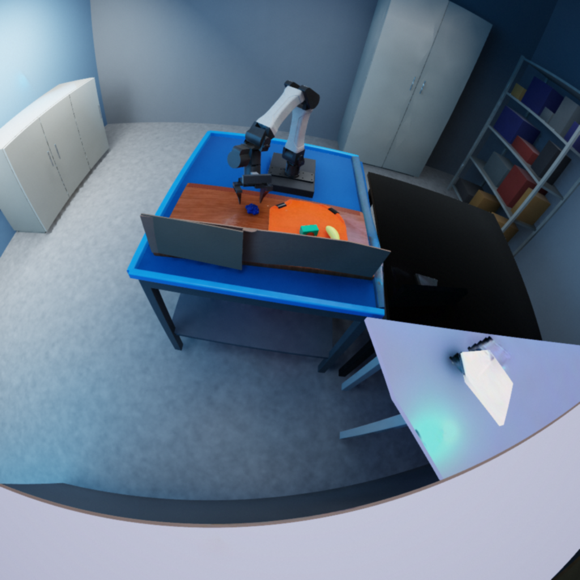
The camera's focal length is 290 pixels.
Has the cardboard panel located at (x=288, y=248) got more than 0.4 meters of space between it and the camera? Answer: yes
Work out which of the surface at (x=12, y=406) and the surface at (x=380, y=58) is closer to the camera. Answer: the surface at (x=12, y=406)
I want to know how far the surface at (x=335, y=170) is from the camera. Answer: roughly 1.35 meters
